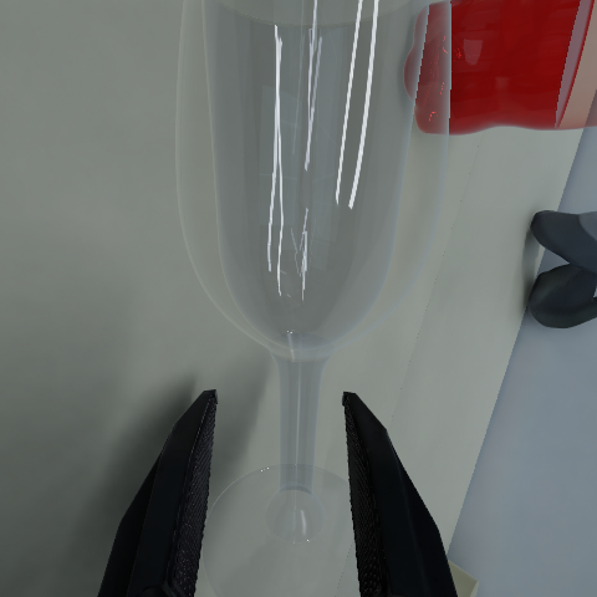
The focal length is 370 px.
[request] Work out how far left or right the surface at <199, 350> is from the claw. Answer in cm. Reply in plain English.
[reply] The left/right displacement of the surface at <199, 350> relative to the tool tip is 2.9 centimetres left.
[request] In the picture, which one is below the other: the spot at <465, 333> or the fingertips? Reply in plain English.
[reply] In the picture, the fingertips are below the spot at <465, 333>.
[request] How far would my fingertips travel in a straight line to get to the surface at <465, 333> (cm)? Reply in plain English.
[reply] The gap from the gripper tips to the surface at <465, 333> is around 31.5 centimetres.
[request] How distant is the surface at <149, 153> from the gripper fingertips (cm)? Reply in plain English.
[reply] From the fingertips, the distance to the surface at <149, 153> comes to 8.3 centimetres.
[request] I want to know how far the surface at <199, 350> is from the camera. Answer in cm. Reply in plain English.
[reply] The z-distance from the camera to the surface at <199, 350> is 13.2 centimetres.
